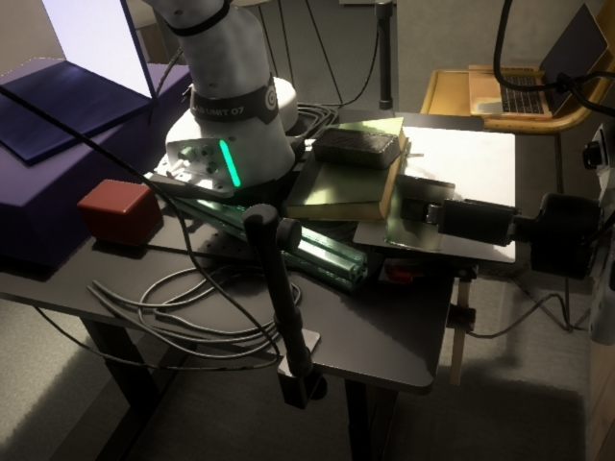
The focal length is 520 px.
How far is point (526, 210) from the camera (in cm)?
204.7
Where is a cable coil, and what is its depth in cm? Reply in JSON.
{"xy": [156, 332], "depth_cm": 65.3}
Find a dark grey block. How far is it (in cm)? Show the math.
Pixel: (384, 148)
Endpoints: (311, 143), (400, 153)
Apparent size = √((400 - 311)² + (153 - 143)²) = 90 px
True size ≈ 13.4 cm
Distance = focal length · true size / apparent size = 520 · 13.4 / 90 = 77.4 cm
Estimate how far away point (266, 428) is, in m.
1.60
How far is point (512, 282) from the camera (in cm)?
191.6
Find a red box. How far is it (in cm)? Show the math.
Pixel: (120, 204)
Endpoints: (115, 240), (124, 182)
Apparent size = √((124 - 115)² + (240 - 182)²) = 59 px
True size ≈ 9.2 cm
Distance = focal length · true size / apparent size = 520 · 9.2 / 59 = 81.1 cm
